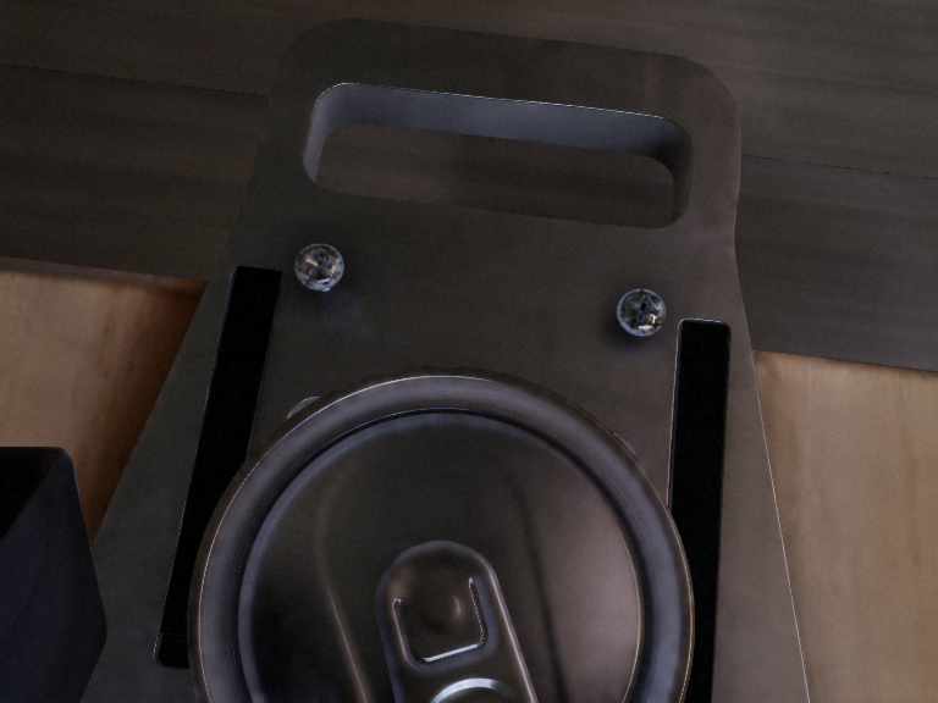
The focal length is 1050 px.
Q: State the lateral offset of the surface at 756,433 with respect to the gripper tips. Use a full sentence.
A: To line the gripper up with the surface at 756,433, it needs to move 5.8 centimetres to the right.
Q: how far left-right is the surface at 142,436 relative to the hand
Use a full sentence.
A: Laterally, the surface at 142,436 lies away from the gripper tips by 8.8 centimetres to the left.
Q: how far forward must the claw go to be level with the surface at 142,436
Use a full sentence.
A: The approach depth from the fingertips to the surface at 142,436 is about 12.3 centimetres.
Q: In the end effector's frame, what is the left/right and up/down move toward the surface at 614,449? Use a full sentence.
A: Getting the TCP in line with the surface at 614,449 takes 0.5 centimetres to the right and 0.4 centimetres down.
Q: How far is the surface at 614,449 in front of your fingers, counting only the gripper's forward direction? Use a full sentence.
A: The gripper's remaining advance to be level with the surface at 614,449 is 0.7 centimetres.
Q: How far from the camera would you say the surface at 756,433 is? Use a full sentence.
A: The z-distance from the camera to the surface at 756,433 is 25.0 centimetres.
